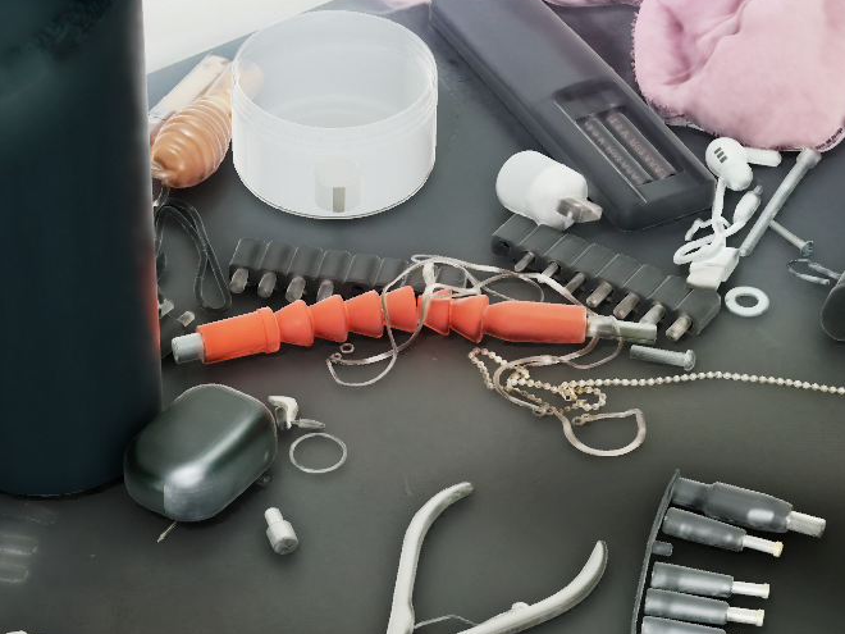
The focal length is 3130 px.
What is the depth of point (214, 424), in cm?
109.4
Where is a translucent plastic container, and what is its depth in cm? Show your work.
Position in the image: (339, 154)
Edge pixels: (232, 114), (436, 114)
Size in the image = 436 - 232 = 204 px
Actual size ≈ 7.9 cm
Distance = focal length * actual size / size in the image = 3130 * 7.9 / 204 = 121.2 cm
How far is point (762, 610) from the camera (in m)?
1.053
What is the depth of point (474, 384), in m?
1.149
